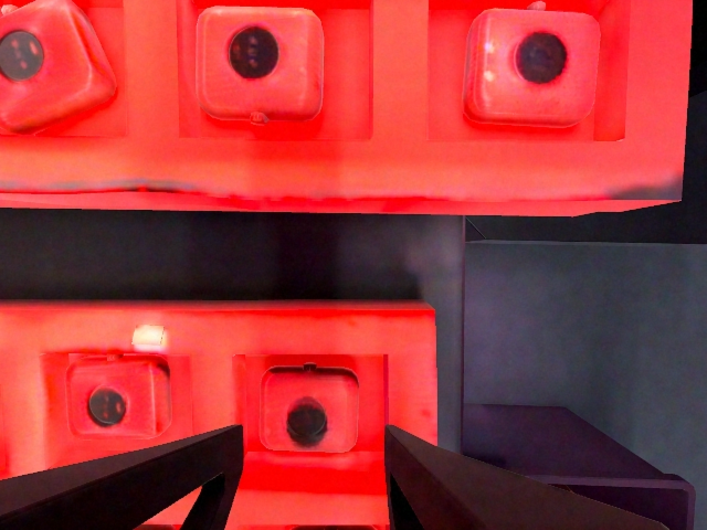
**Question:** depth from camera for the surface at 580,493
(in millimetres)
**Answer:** 840mm

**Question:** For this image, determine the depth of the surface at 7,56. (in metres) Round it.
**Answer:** 0.10m

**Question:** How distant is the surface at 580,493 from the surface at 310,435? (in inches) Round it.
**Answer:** 42in

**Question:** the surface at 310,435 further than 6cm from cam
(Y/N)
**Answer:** Y

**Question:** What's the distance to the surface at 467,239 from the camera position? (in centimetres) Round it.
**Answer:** 73cm

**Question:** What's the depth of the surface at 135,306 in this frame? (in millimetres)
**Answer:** 137mm

